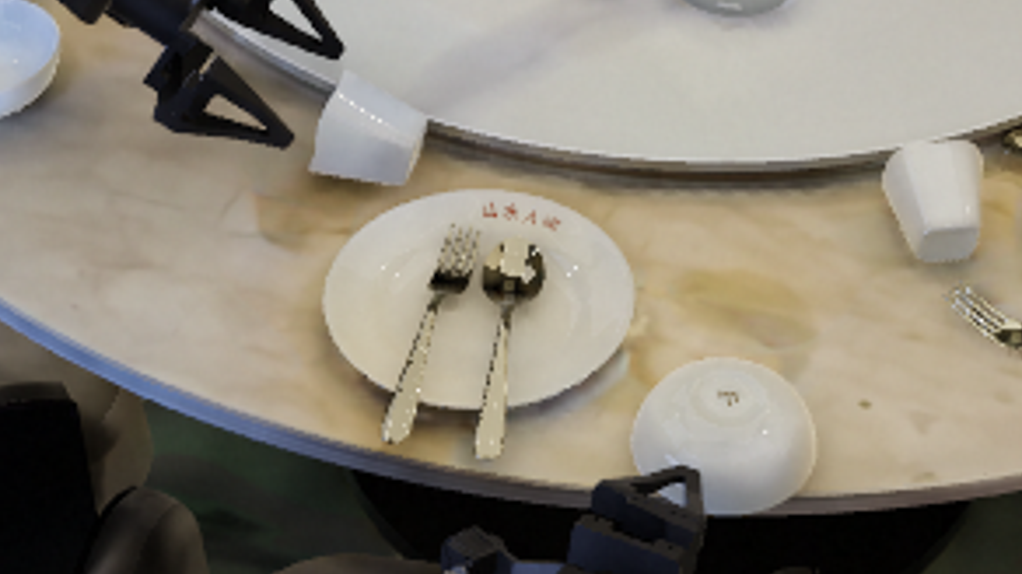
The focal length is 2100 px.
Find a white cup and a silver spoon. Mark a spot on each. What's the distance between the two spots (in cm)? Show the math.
White cup: at (372, 131), depth ≈ 144.9 cm
Silver spoon: at (512, 288), depth ≈ 141.1 cm
Offset across the image ≈ 14.9 cm
Depth offset = 144.9 − 141.1 = 3.8 cm
Straight-line distance = √(offset across the image² + depth offset²) = √(14.9² + 3.8²) = 15.4 cm
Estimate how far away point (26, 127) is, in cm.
150.0
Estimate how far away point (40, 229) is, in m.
1.430
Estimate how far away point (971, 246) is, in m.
1.468
